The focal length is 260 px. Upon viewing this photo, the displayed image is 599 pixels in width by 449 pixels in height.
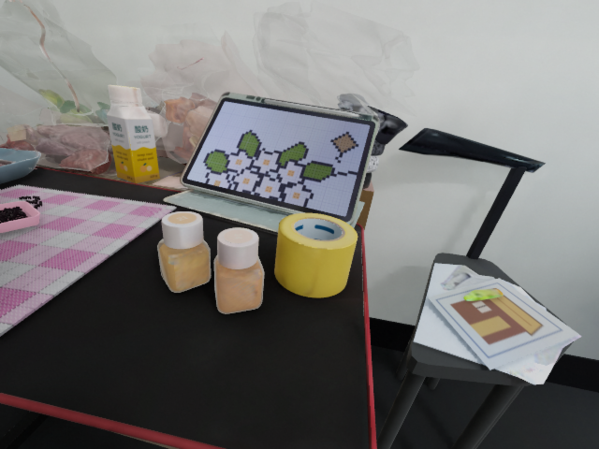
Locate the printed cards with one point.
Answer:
[446,316]

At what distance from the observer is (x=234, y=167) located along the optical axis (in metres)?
0.376

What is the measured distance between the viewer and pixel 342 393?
0.149 m

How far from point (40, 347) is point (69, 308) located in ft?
0.104

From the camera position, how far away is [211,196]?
38.5cm

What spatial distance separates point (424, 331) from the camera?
0.407m

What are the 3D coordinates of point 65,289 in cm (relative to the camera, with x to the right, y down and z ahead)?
(-17.4, 4.9, 19.5)

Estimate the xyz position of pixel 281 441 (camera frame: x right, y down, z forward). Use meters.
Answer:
(-0.009, 0.104, 0.125)

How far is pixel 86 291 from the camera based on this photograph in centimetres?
19.6

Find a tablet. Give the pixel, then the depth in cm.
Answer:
(299,160), 36.8 cm

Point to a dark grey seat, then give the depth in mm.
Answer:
[503, 390], 425 mm

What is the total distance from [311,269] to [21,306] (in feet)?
0.644

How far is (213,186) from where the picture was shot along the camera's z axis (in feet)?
1.211

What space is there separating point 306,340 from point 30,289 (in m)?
0.199

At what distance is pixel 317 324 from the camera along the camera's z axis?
193 millimetres

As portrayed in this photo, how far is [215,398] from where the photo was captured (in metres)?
0.138

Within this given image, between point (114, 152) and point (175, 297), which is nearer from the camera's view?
point (175, 297)

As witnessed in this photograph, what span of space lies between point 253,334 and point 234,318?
0.066ft

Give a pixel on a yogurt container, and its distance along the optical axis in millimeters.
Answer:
(138, 139), 399 millimeters

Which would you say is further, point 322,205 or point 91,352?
point 322,205

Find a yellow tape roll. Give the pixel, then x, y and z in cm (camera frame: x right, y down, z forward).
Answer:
(310, 260), at (0.8, 2.8, 20.1)
